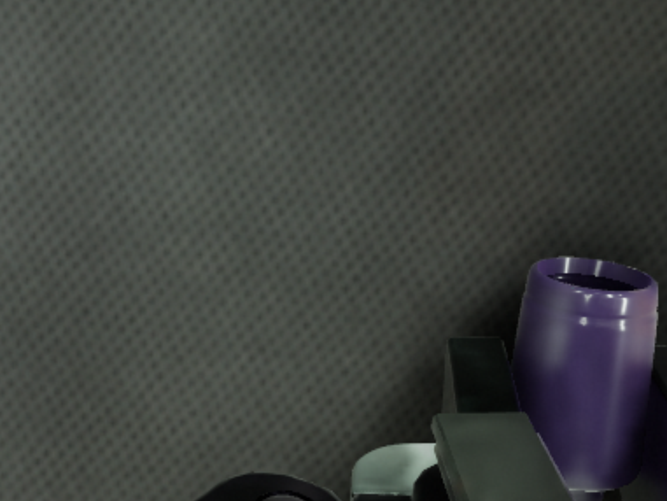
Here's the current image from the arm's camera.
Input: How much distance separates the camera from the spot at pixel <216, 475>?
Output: 7.3in
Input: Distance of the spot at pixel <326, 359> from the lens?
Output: 7.1in
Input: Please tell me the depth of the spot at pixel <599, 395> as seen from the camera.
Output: 6.2in
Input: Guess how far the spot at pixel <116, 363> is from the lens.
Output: 7.1in
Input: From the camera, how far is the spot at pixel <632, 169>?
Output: 6.7in
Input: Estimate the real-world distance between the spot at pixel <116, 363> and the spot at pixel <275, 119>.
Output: 1.6in
